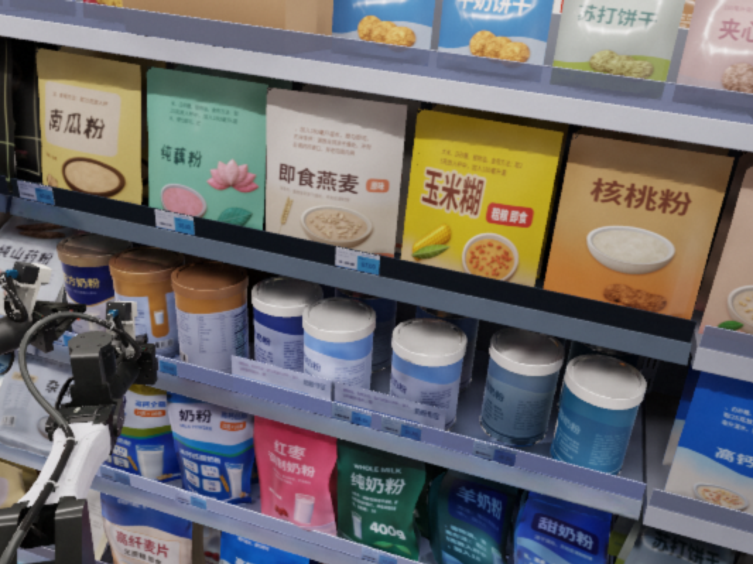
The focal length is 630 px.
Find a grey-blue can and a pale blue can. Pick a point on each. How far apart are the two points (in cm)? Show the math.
Grey-blue can: pixel (512, 419), depth ≈ 109.2 cm
Pale blue can: pixel (335, 341), depth ≈ 107.7 cm
Gap across the image ≈ 33.3 cm
Depth gap = 109.2 - 107.7 = 1.5 cm
Distance = sqrt(gap across the image^2 + depth gap^2) = sqrt(33.3^2 + 1.5^2) = 33.3 cm
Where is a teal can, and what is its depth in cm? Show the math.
Position in the image: (608, 403)
Opposite edges: (583, 466), (611, 357)
Apparent span = sqrt((611 - 583)^2 + (466 - 357)^2) = 113 px
Physical span ≈ 18.9 cm
Depth = focal length * physical span / apparent span = 630 * 18.9 / 113 = 105.4 cm
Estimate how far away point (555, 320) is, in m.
0.931
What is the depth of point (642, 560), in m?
1.131
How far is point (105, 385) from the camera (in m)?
0.904
